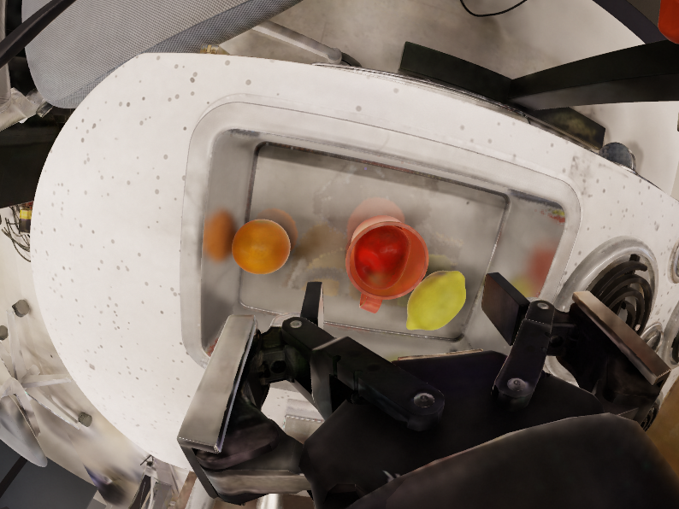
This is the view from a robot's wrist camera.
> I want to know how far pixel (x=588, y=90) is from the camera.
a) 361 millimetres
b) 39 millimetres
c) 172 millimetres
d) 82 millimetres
a
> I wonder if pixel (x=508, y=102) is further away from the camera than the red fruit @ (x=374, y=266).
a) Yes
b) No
a
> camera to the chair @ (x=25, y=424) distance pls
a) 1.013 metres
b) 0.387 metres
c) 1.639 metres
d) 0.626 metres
d
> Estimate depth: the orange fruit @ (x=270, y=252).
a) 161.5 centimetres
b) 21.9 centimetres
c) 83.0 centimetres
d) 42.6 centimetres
b
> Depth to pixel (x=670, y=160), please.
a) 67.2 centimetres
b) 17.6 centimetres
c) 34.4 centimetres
a
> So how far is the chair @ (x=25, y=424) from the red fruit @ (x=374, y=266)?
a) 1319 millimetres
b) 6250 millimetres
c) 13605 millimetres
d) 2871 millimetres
a
